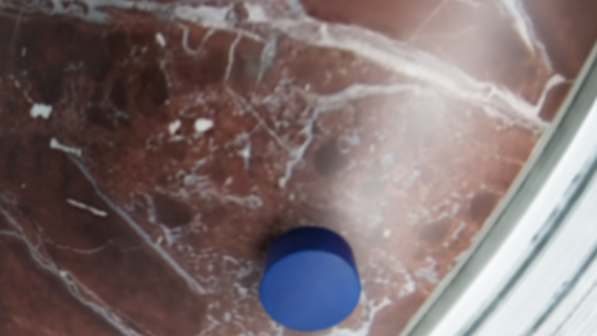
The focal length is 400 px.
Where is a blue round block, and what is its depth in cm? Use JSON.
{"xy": [300, 284], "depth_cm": 11.6}
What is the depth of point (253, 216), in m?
0.12
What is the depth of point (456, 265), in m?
0.13
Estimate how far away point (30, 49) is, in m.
0.10
